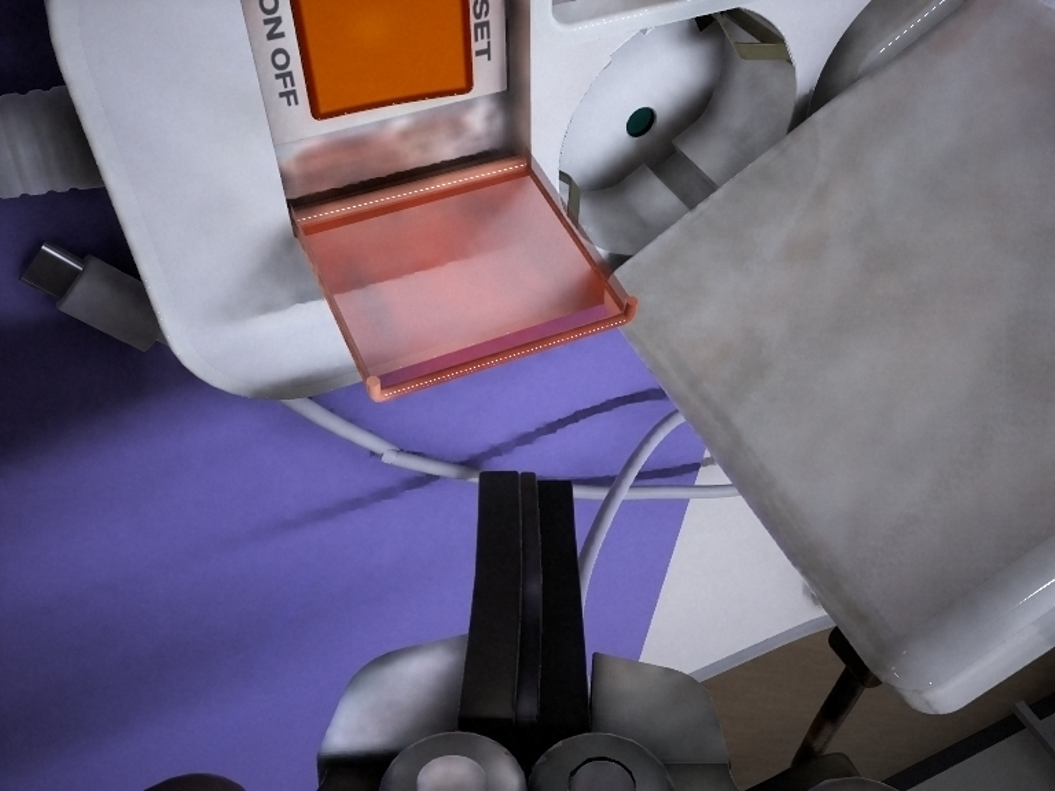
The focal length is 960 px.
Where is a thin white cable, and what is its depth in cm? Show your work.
Pixel: (139, 326)
Opposite edges: (87, 323), (115, 267)
Span in the image = √((115 - 87)² + (323 - 267)²) = 63 px
Real span ≈ 1.0 cm
Distance = focal length × real span / span in the image = 960 × 1.0 / 63 = 15.2 cm
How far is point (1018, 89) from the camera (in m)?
0.12
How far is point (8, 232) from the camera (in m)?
0.15
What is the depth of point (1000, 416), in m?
0.11
